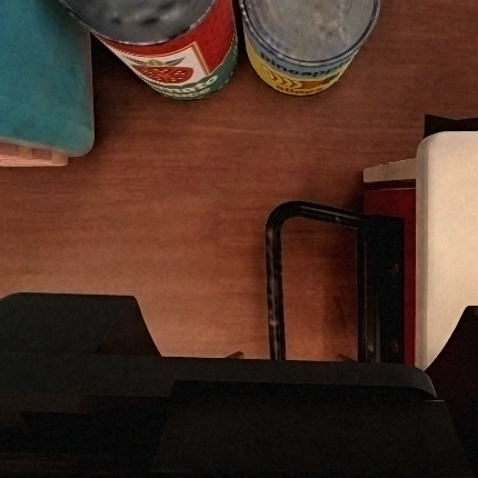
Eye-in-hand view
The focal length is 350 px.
in-plane offset from the gripper axis to point [385, 278]: Right: 2 in, up: 1 in
axial distance tip to point [106, 280]: 2 in
sideways offset of point [106, 280] from fingertips: Left: 4 in
